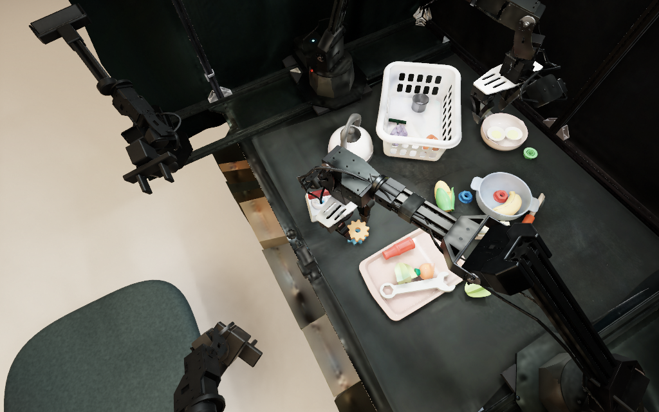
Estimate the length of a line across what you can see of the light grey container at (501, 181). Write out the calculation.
Physical span ~ 12.5 cm
Edges: (477, 203), (528, 187)
Span in the image = sqrt((528 - 477)**2 + (203 - 187)**2) = 53 px
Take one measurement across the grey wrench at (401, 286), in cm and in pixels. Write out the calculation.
Physical span ~ 13.9 cm
Edges: (379, 289), (443, 282)
Span in the image = sqrt((443 - 379)**2 + (289 - 282)**2) = 64 px
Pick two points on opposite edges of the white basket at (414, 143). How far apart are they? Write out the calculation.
Physical span ~ 26.8 cm
Edges: (416, 158), (424, 63)
Span in the image = sqrt((424 - 416)**2 + (158 - 63)**2) = 95 px
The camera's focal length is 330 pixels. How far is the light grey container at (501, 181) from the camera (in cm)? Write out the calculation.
Distance from the camera = focal length * physical span / span in the image = 330 * 12.5 / 53 = 77.8 cm
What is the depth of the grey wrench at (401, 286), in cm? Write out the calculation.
Distance from the camera = focal length * physical span / span in the image = 330 * 13.9 / 64 = 71.7 cm
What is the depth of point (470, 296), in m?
0.70
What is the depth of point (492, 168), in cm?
86.6
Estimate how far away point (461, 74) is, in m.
1.03
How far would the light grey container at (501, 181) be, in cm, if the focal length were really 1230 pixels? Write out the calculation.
Distance from the camera = focal length * physical span / span in the image = 1230 * 12.5 / 53 = 290.1 cm
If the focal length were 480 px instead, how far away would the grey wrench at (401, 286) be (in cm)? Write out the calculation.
Distance from the camera = focal length * physical span / span in the image = 480 * 13.9 / 64 = 104.2 cm
